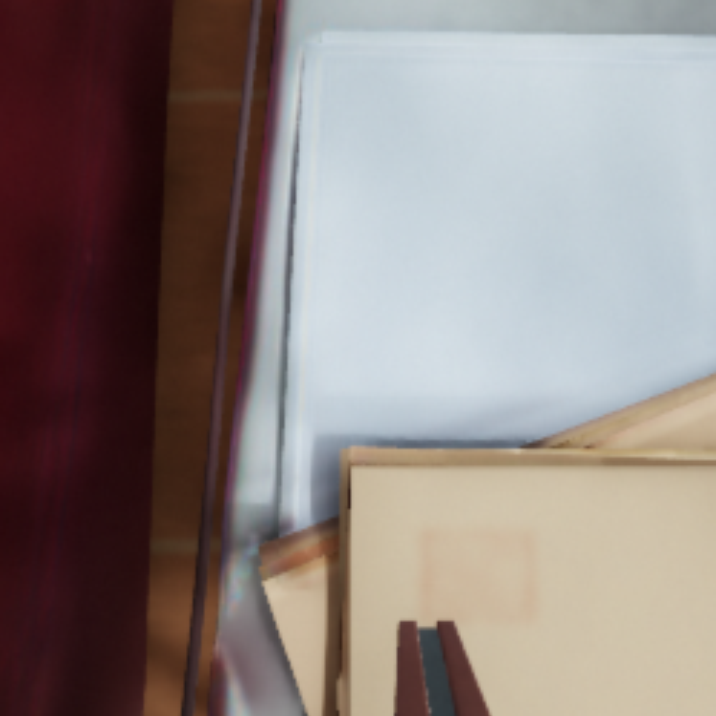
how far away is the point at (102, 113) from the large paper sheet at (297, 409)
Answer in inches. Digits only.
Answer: 19.1
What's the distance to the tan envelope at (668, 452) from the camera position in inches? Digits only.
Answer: 6.3
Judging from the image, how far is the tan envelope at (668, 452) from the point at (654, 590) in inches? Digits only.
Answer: 1.7
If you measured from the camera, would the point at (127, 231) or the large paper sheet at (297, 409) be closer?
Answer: large paper sheet at (297, 409)
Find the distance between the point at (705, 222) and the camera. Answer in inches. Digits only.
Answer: 6.6
